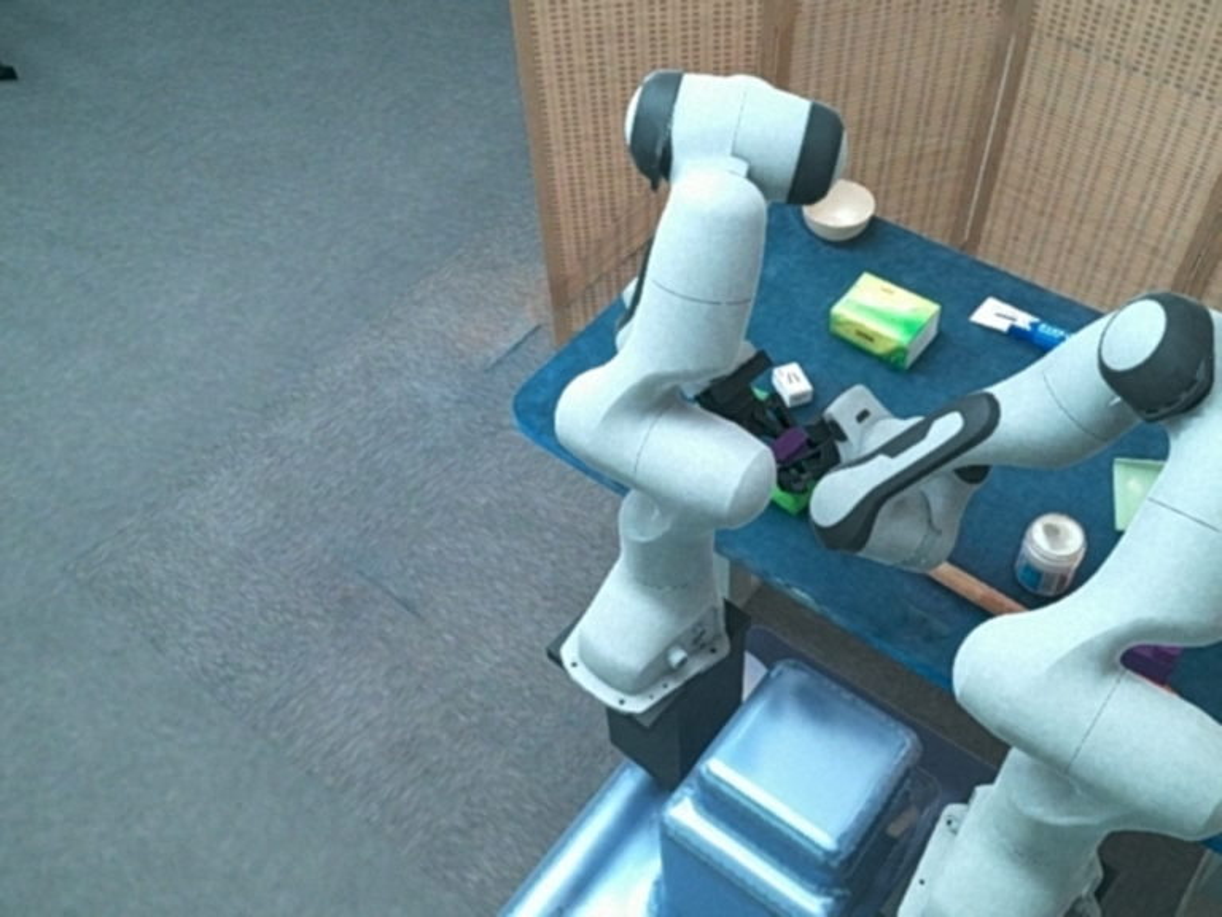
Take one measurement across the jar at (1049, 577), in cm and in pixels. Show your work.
Real span ~ 6.7 cm
Opposite edges: (1017, 565), (1069, 585)
Apparent span = sqrt((1069 - 1017)**2 + (585 - 565)**2) = 56 px
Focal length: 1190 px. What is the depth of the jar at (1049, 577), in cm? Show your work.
Distance = focal length * real span / apparent span = 1190 * 6.7 / 56 = 142.4 cm
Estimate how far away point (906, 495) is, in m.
1.29
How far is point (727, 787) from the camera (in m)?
1.38
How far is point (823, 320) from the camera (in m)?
1.88
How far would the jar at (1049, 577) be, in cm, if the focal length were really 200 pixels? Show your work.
Distance = focal length * real span / apparent span = 200 * 6.7 / 56 = 23.9 cm
